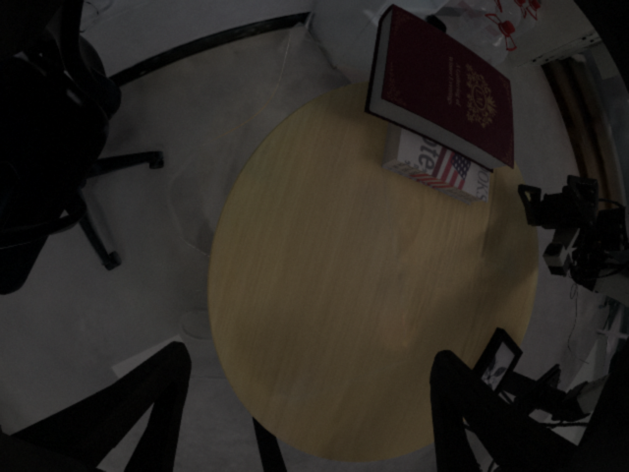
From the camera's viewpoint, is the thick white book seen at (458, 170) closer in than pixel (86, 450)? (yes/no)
no
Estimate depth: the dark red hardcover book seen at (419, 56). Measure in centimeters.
about 28.0 centimeters
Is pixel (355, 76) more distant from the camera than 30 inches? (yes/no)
yes
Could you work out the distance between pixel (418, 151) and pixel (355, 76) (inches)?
about 35.3 inches
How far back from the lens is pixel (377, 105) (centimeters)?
about 28.8 centimeters
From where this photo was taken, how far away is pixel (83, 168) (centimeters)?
about 46.2 centimeters
